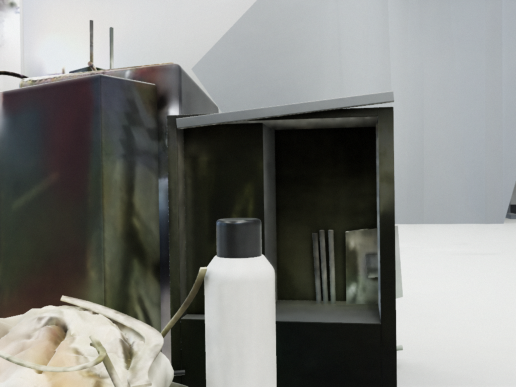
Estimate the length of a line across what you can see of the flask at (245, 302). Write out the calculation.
True size ≈ 7.5 cm
Edges: (204, 303), (275, 302)
Size in pixels = √((275 − 204)² + (303 − 302)²) = 71 px
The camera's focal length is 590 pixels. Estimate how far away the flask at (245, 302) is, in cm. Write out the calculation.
Distance from the camera = focal length × true size / size in pixels = 590 × 7.5 / 71 = 62.3 cm
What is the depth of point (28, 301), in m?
0.935
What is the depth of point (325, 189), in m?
0.953
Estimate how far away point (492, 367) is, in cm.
92.3
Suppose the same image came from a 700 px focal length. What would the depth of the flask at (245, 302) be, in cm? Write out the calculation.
Distance from the camera = focal length × true size / size in pixels = 700 × 7.5 / 71 = 73.9 cm
